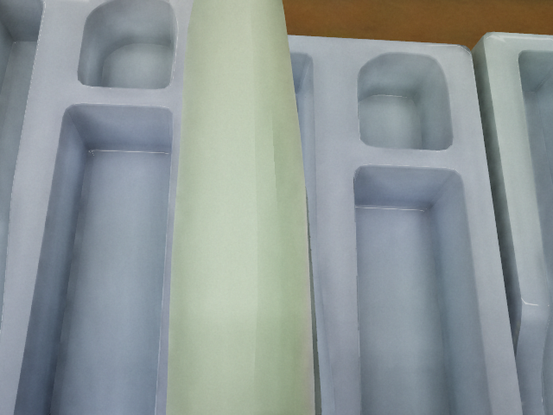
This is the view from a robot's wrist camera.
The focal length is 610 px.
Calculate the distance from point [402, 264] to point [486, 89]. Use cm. 7.7 cm
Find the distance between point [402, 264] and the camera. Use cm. 24.6 cm
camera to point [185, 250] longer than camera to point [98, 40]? no
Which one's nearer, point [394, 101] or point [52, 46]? point [52, 46]
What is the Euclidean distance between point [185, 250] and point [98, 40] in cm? 18.2 cm
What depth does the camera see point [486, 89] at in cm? 24.6 cm
